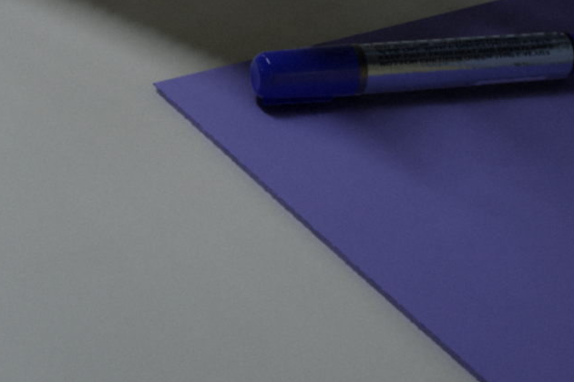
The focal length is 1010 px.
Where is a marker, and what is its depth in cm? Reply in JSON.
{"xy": [503, 55], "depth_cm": 36.7}
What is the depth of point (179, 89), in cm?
36.1
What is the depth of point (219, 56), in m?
0.390
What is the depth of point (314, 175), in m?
0.318
